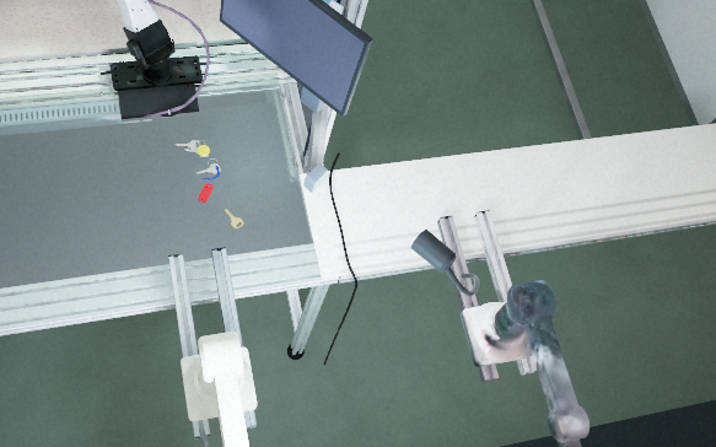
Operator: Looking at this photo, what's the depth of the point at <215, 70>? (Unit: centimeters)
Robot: 195 centimetres.
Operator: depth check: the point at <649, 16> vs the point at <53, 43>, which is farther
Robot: The point at <649, 16>.
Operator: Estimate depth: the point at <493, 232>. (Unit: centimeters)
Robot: 186 centimetres.
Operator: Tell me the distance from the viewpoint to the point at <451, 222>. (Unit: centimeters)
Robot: 185 centimetres.
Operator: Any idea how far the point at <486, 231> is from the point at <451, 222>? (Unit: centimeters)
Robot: 8 centimetres.
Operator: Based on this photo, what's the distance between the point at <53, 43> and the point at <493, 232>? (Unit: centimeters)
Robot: 109 centimetres.
